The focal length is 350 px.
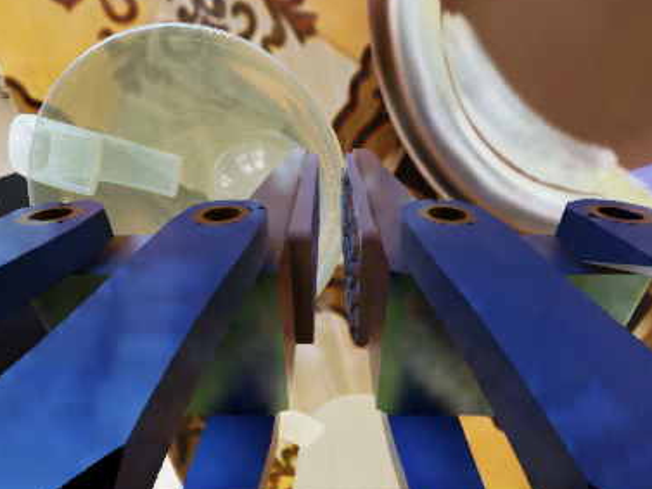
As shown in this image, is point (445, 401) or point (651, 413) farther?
point (445, 401)

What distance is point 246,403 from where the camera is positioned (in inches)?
1.71

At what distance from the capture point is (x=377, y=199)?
0.057 m

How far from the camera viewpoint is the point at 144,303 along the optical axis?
23 millimetres

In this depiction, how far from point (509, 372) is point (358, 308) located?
3.4 cm

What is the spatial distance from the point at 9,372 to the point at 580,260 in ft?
0.155

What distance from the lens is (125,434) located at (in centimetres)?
1.4

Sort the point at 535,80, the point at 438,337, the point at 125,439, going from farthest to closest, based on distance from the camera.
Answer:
1. the point at 535,80
2. the point at 438,337
3. the point at 125,439

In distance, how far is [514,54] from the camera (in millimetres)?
171

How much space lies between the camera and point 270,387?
0.042 m

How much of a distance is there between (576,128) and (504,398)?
0.202m

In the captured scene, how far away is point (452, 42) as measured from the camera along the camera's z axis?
0.534ft

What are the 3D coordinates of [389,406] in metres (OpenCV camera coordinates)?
(0.008, 0.022, 0.044)

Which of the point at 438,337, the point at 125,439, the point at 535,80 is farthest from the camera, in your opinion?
the point at 535,80

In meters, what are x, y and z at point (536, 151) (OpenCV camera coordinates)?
(0.102, -0.043, 0.173)

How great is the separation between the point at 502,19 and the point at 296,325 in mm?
183

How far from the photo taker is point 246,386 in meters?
0.042

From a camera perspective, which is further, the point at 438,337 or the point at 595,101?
the point at 595,101

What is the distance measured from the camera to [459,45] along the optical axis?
0.542ft

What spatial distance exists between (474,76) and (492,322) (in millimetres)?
179

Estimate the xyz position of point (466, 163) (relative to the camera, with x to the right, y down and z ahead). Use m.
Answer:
(0.058, -0.033, 0.149)

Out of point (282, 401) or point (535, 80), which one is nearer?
point (282, 401)
